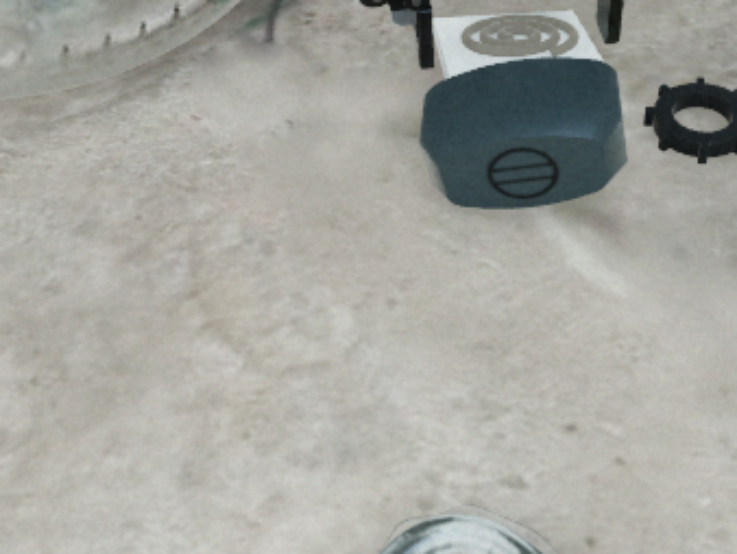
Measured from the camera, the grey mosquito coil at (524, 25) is 52.3 cm away.
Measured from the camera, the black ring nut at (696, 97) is 49.3 cm away.
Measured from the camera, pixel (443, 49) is 51.0 cm away.
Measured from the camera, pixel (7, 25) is 48.3 cm away.
